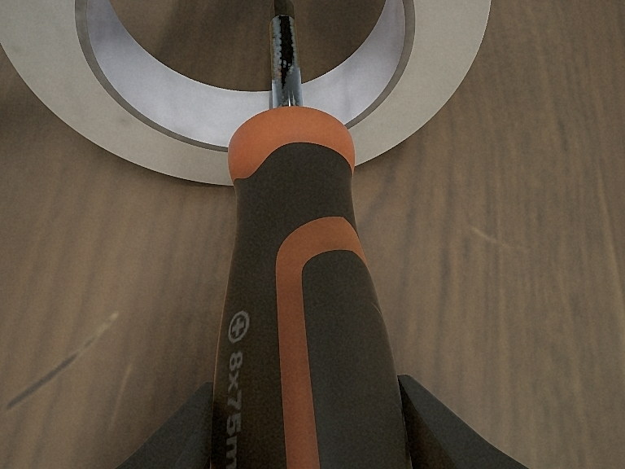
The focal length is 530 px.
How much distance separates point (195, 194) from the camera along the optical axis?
0.183 meters

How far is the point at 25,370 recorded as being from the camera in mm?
153

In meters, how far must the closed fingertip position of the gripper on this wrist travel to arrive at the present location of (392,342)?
0.052

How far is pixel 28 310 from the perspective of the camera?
16.2 cm

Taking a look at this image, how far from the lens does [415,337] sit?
0.159 metres

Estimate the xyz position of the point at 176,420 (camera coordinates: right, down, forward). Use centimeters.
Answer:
(-2.3, 3.1, 8.9)

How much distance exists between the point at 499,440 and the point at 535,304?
43 millimetres

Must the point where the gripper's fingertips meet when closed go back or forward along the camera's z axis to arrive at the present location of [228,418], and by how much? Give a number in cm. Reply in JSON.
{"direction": "back", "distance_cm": 2.1}

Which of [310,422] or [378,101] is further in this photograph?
[378,101]

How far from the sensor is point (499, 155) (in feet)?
0.630

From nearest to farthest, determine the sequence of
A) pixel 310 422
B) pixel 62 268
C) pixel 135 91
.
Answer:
pixel 310 422, pixel 135 91, pixel 62 268

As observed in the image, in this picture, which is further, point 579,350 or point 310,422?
point 579,350

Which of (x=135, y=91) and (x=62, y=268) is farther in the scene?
(x=62, y=268)

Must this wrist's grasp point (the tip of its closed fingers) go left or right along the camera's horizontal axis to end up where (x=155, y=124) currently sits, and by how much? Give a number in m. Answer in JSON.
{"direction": "left", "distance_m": 0.044}

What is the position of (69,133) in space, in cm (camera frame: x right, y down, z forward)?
(-8.9, -3.7, 19.5)

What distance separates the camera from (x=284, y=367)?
9.1 cm

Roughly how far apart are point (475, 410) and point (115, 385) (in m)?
0.102

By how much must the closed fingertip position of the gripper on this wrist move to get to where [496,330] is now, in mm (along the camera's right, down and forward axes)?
(56, -7, 47)

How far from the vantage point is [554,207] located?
18.2 cm

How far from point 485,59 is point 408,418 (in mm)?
166

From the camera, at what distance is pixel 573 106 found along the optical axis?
0.668 ft

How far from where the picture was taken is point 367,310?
10.2cm

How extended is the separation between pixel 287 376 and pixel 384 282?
83 mm

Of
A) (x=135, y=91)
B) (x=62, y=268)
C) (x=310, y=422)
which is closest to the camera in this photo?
(x=310, y=422)

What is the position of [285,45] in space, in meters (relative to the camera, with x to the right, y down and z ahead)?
(-0.008, -0.055, 0.154)

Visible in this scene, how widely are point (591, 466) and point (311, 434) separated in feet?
0.327

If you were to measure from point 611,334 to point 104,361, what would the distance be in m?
0.151
